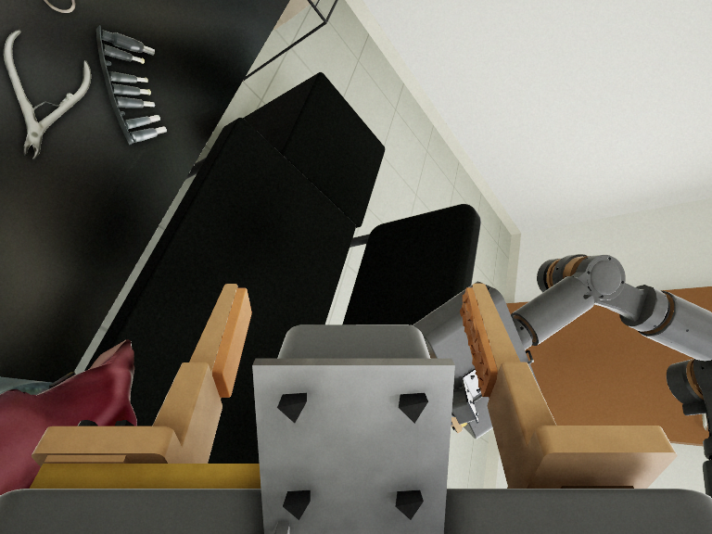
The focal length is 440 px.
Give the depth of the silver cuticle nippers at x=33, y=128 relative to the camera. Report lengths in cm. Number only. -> 39.7
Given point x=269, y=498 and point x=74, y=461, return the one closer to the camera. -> point x=269, y=498
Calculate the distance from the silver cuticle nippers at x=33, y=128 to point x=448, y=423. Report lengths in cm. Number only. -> 47.3
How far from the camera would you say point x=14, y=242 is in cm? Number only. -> 38.0
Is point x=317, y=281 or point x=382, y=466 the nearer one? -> point x=382, y=466
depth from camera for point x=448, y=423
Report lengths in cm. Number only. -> 6.2
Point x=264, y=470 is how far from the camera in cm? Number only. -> 6.4
